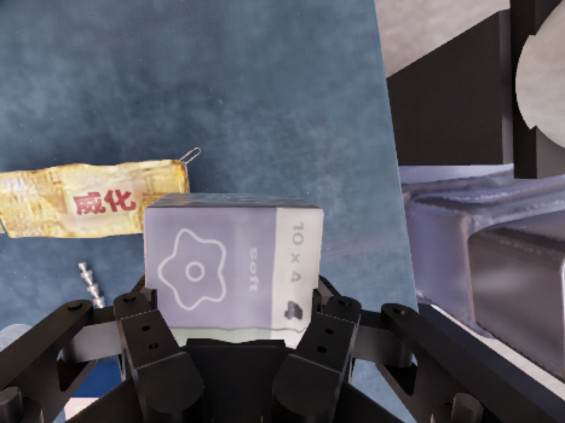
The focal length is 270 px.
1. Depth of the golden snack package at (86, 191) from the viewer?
Measured from the camera, the golden snack package at (86, 191) is 19.2 cm away.
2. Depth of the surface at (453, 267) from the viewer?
Measured from the camera, the surface at (453, 267) is 47.7 cm away.
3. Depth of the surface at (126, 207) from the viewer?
Measured from the camera, the surface at (126, 207) is 20.3 cm away.
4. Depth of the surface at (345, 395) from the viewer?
Measured from the camera, the surface at (345, 395) is 6.9 cm away.
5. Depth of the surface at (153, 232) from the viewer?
Measured from the camera, the surface at (153, 232) is 10.3 cm away.
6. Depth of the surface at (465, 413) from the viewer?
Measured from the camera, the surface at (465, 413) is 7.1 cm away.
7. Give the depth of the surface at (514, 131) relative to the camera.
Along the camera's viewing axis, the surface at (514, 131) is 31.2 cm out.
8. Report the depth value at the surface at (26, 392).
The distance between the lens and the surface at (26, 392) is 5.7 cm.
